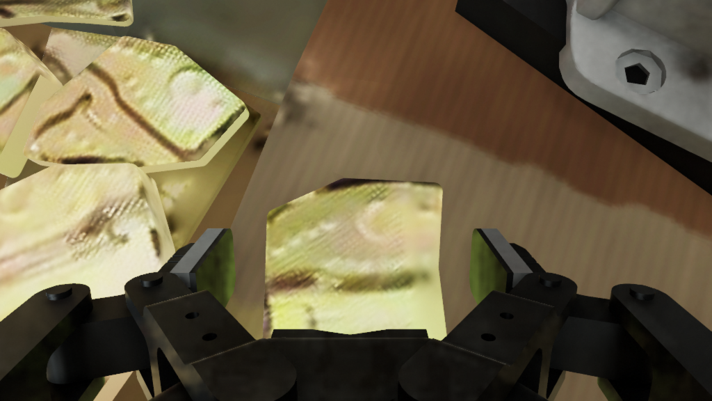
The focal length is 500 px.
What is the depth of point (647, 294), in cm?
10.8
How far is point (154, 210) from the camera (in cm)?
17.1
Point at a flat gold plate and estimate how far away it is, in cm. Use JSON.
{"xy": [160, 130], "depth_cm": 18.2}
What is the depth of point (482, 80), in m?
0.196
